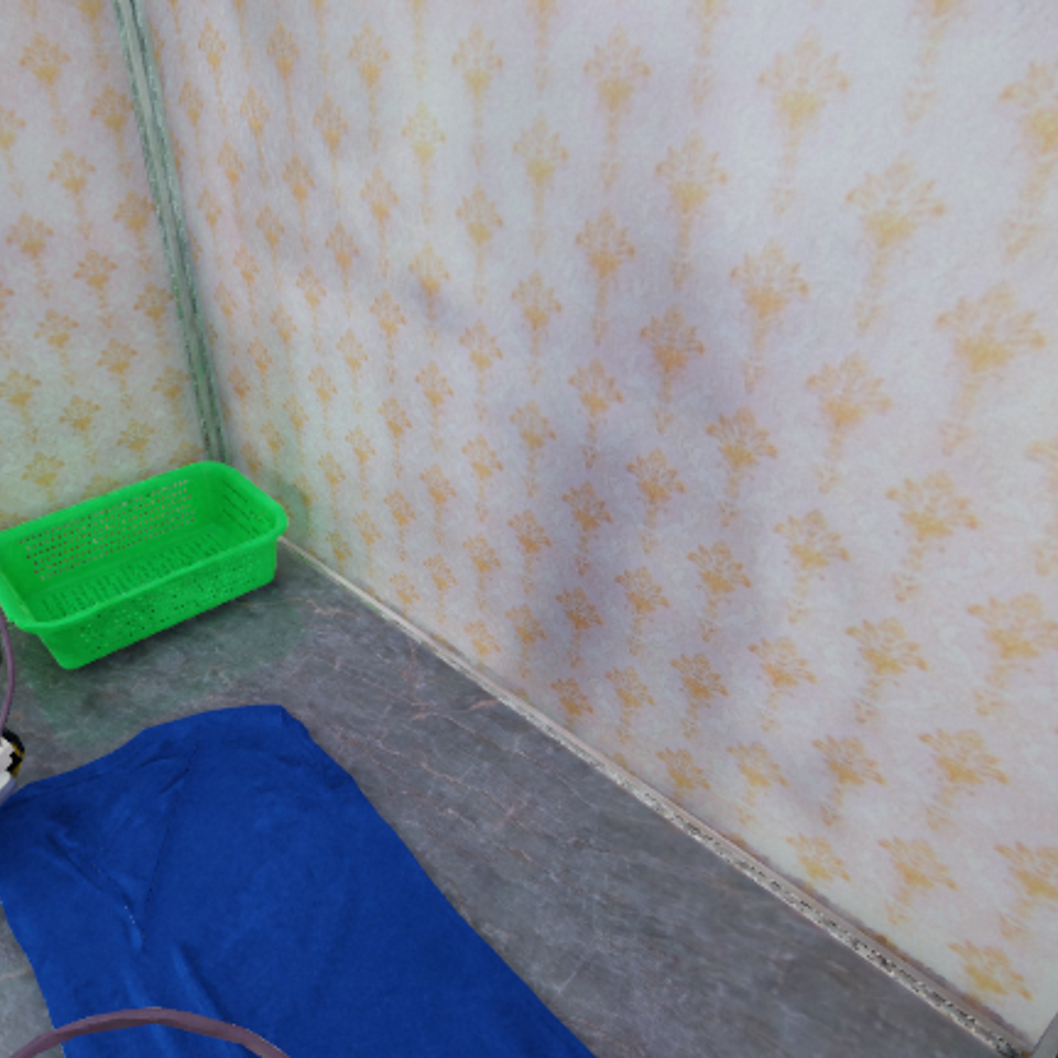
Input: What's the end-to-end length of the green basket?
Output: Approximately 0.37 m.
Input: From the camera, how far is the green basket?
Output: The camera is 1.34 m from the green basket.
